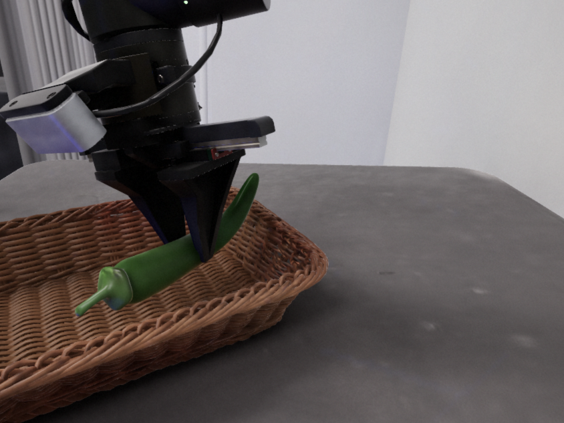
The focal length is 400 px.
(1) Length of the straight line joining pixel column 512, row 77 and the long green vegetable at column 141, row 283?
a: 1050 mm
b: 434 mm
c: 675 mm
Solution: c: 675 mm
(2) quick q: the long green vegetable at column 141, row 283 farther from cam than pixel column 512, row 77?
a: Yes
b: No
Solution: b: No
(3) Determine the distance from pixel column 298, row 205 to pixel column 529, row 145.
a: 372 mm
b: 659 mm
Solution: a: 372 mm
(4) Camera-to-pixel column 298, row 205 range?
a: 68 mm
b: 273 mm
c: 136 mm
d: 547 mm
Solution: d: 547 mm
